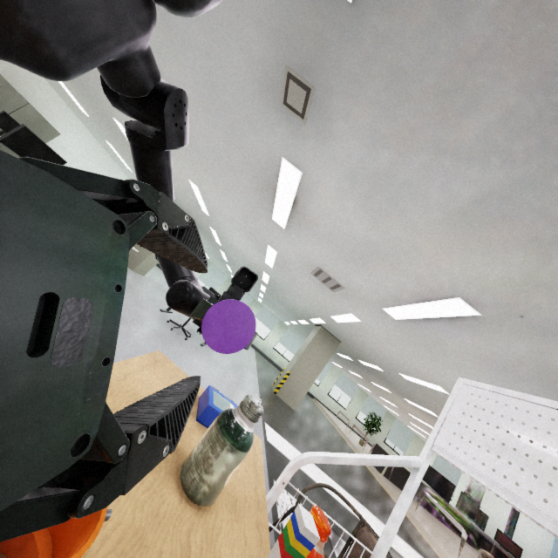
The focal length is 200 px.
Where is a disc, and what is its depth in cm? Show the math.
Location: (235, 322)
Edge pixels: (208, 346), (248, 306)
Apparent span = √((248 - 208)² + (346 - 306)²) = 57 px
Actual span ≈ 6.2 cm
Depth = focal length · actual span / apparent span = 200 · 6.2 / 57 = 21.8 cm
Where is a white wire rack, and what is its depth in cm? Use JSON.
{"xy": [438, 432], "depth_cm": 46.4}
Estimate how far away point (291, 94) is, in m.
1.48
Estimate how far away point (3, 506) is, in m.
0.04
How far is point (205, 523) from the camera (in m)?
0.25
